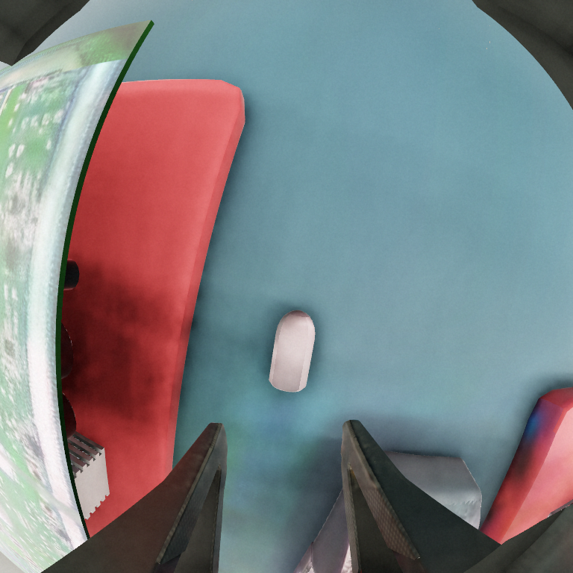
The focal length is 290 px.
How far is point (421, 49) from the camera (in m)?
0.11
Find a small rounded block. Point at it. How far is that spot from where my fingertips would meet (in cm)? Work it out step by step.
Where the fingertips would meet: at (284, 433), depth ≈ 9.3 cm
Small rounded block: at (295, 337), depth ≈ 11.4 cm
Forward = object depth - fingertip depth = 11.4 - 9.3 = 2.1 cm
Right of the fingertips ≈ 0.4 cm
Down from the fingertips ≈ -3.2 cm
Distance = sqrt(forward^2 + right^2 + down^2) = sqrt(2.1^2 + 0.4^2 + (-3.2)^2) = 3.8 cm
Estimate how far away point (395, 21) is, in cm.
11.3
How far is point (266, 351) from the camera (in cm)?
13.0
